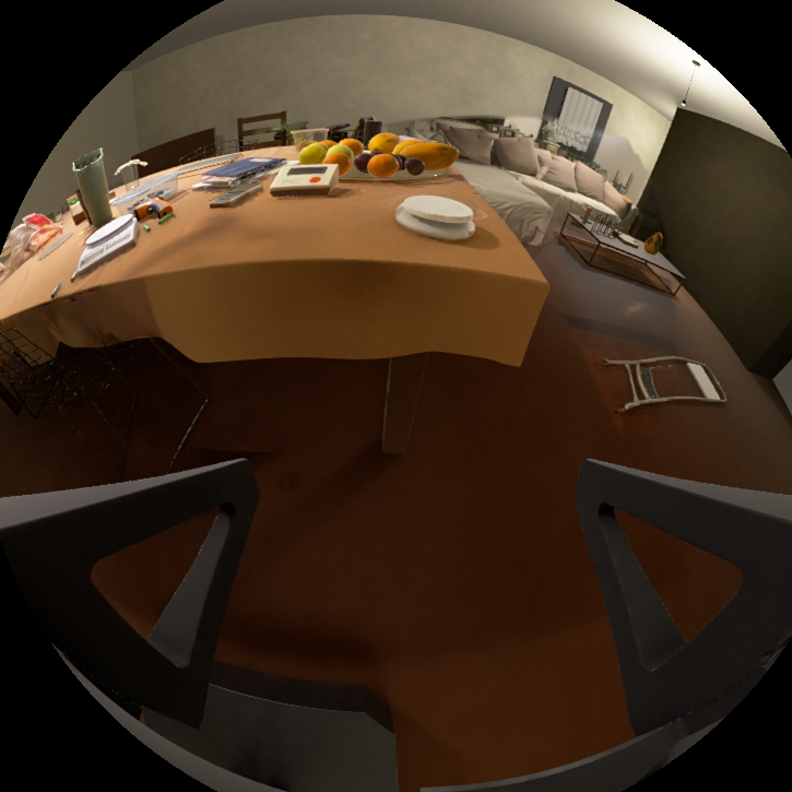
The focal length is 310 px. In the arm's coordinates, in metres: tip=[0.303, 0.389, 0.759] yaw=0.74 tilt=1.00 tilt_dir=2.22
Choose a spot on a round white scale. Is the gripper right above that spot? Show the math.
Round white scale: at (444, 222)
Spot straight below the gripper: (376, 580)
Gap right in the picture ≈ 0.048 m
Gap up in the picture ≈ 0.418 m
Picture right, in the arm's axes = (cos(yaw), sin(yaw)) = (cos(0.74), sin(0.74)) = (0.738, 0.674)
Picture up, in the arm's axes = (-sin(yaw), cos(yaw)) = (-0.674, 0.738)
Move = gap right · picture right + gap up · picture up = 0.048 · (0.738, 0.674) + 0.418 · (-0.674, 0.738) = (-0.246, 0.341) m
Target = tip + move = (0.303, 0.389) + (-0.246, 0.341) = (0.057, 0.730) m
Distance to move = √((-0.246)² + 0.341²) = 0.420 m
Lined up (within 0.02 m)? 0.420 ≥ 0.02, so no
